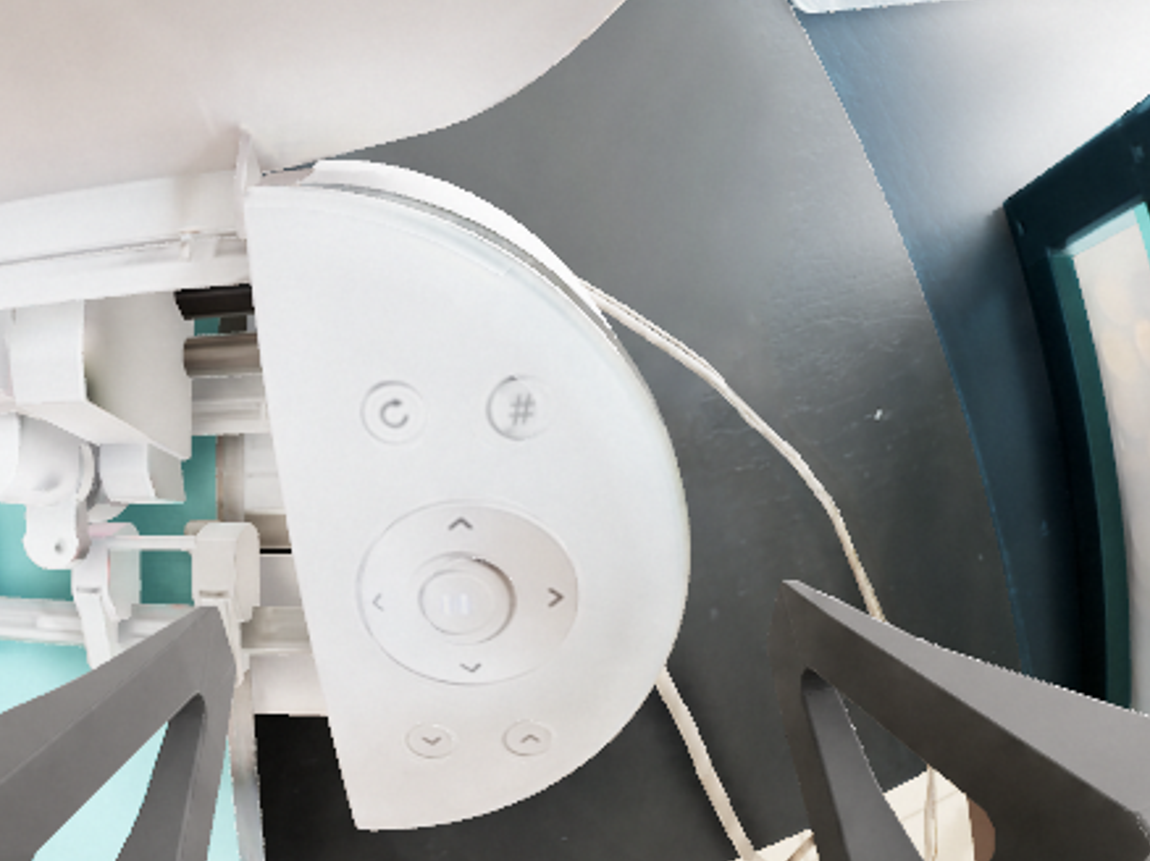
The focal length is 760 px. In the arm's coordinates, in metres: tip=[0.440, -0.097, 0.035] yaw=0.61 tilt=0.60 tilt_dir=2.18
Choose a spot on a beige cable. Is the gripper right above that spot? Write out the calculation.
Beige cable: at (725, 815)
Where the gripper would land: (499, 621)
Error right in the image ≈ 0.063 m
Error up in the image ≈ -0.071 m
Image right, in the arm's axes = (cos(yaw), sin(yaw)) = (cos(0.61), sin(0.61)) = (0.820, 0.573)
Image up, in the arm's axes = (-sin(yaw), cos(yaw)) = (-0.573, 0.820)
Move = error right × image right + error up × image up = 0.063 × (0.820, 0.573) + (-0.071) × (-0.573, 0.820) = (0.092, -0.022) m
Target = tip + move = (0.440, -0.097) + (0.092, -0.022) = (0.532, -0.119) m
Distance to move = √(0.092² + (-0.022)²) = 0.095 m
Lined up (within 0.02 m)? 0.095 ≥ 0.02, so no
